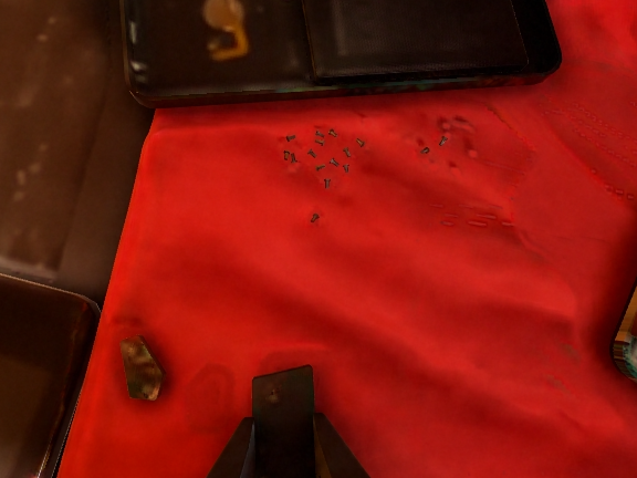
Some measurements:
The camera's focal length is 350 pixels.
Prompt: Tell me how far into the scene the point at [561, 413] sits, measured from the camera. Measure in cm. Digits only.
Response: 11.4

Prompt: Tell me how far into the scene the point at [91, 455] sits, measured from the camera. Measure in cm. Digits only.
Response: 9.3

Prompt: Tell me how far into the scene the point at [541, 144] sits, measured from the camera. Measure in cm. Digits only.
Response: 13.7

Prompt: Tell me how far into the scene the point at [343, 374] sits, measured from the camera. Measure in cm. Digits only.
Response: 10.6

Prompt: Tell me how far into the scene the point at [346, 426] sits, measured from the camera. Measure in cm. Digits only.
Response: 10.2

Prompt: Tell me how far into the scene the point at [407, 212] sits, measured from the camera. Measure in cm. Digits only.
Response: 11.9

